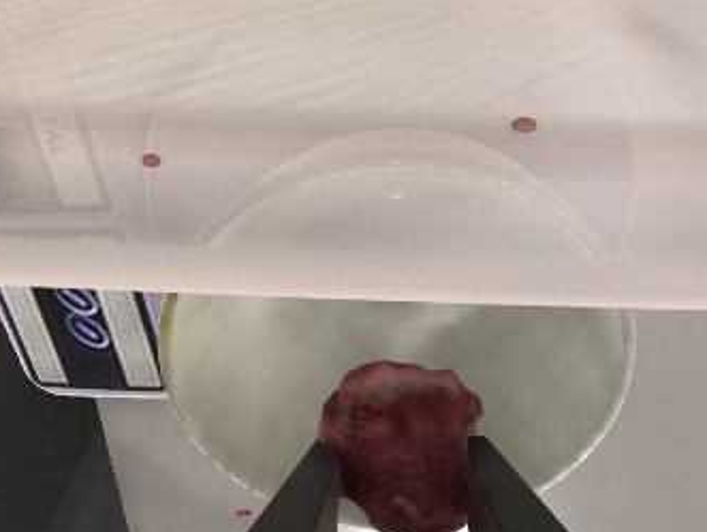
Q: Give the depth of the small red meat chunk near (398, 432) relative to the camera. Answer in a sentence.
A: Its depth is about 12.8 centimeters.
Q: Quick one: the surface at (554, 434) nearer the lens than the surface at (611, 528)?
A: Yep.
Q: Please compare the surface at (699, 473) and the surface at (33, 468) and say which is nearer to the camera. Tell me briefly.
A: Looks like the surface at (699, 473).
Q: How much is the distance from the small red meat chunk near (398, 432) to the surface at (33, 468)? Tell me briefly.
A: Looks like 41.6 centimeters.
Q: depth from camera for the surface at (428, 372)
Tell me briefly.
A: Roughly 13.2 centimeters.
Q: Say how much deeper the surface at (291, 434) sits than the surface at (481, 449). Answer in a sentence.
A: The surface at (291, 434) is 5.6 centimeters farther back.
